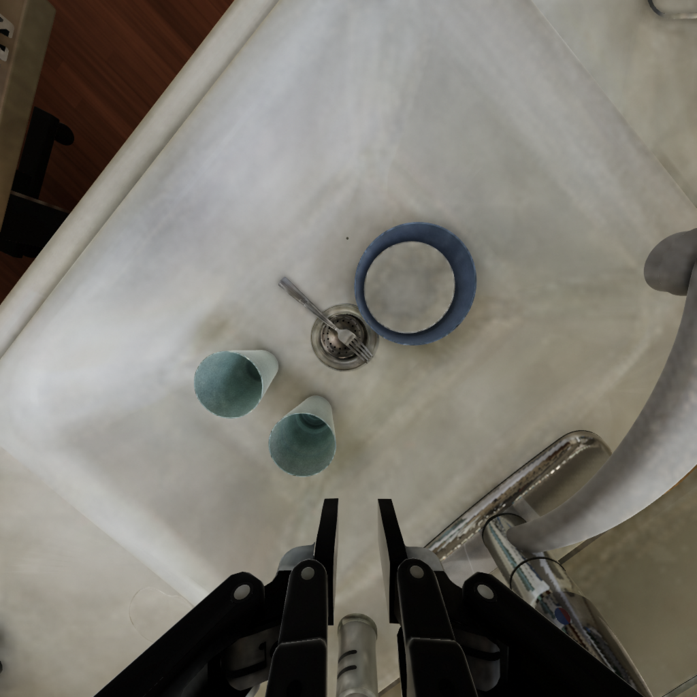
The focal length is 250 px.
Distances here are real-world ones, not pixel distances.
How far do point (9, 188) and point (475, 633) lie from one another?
0.622 m

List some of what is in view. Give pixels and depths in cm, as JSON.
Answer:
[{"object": "faucet spout", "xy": [623, 495], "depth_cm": 12.1}, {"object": "small bowl", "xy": [399, 296], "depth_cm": 41.5}, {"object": "teal cup", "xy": [220, 374], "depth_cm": 37.1}, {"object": "grey air gap cap", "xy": [358, 638], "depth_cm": 26.4}, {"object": "fork", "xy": [293, 290], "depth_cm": 42.2}]

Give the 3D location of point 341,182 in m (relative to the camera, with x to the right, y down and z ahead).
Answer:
(-0.011, -0.251, 0.382)

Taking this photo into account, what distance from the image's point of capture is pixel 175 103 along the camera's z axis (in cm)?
22.3

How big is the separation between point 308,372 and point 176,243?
26.6 cm

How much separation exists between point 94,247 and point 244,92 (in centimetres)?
18.5

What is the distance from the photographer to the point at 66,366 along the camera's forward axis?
26.5 centimetres

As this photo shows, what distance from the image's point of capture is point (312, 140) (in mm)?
282

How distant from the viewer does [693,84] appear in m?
0.208

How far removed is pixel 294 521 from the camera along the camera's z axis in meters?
0.402

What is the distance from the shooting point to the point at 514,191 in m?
0.266

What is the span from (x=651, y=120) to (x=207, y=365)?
50.6 centimetres

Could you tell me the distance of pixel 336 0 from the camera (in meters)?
0.196

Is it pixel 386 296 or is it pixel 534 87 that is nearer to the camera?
pixel 534 87

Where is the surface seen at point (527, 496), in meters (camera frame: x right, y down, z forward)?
(0.170, 0.141, 0.240)

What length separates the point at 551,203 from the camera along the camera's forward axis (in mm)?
246

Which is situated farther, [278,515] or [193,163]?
[278,515]

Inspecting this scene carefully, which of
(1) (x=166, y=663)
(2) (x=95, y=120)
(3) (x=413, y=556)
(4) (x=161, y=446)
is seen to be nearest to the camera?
(1) (x=166, y=663)
